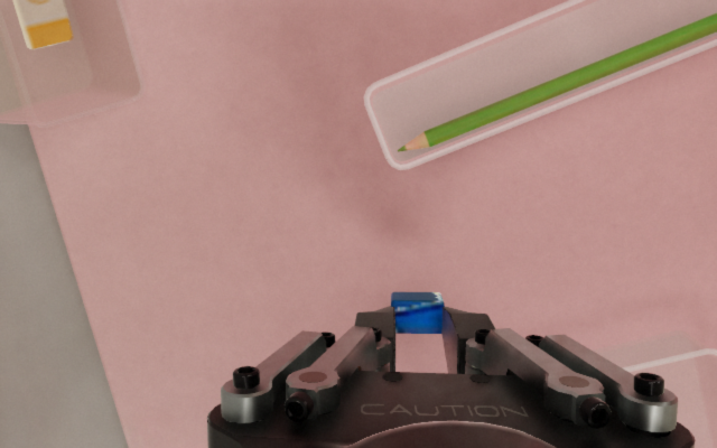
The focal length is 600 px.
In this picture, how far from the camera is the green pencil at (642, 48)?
The green pencil at (642, 48) sits about 245 mm away.
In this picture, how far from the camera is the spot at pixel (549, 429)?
The spot at pixel (549, 429) sits about 112 mm away.
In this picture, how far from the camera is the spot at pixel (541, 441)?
The spot at pixel (541, 441) sits about 89 mm away.
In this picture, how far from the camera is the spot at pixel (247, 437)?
The spot at pixel (247, 437) sits about 108 mm away.
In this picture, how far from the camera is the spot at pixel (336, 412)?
The spot at pixel (336, 412) sits about 118 mm away.
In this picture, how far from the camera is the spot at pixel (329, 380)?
The spot at pixel (329, 380) sits about 119 mm away.
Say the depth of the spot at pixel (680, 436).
It's roughly 111 mm from the lens.
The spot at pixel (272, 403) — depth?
I'd estimate 119 mm.
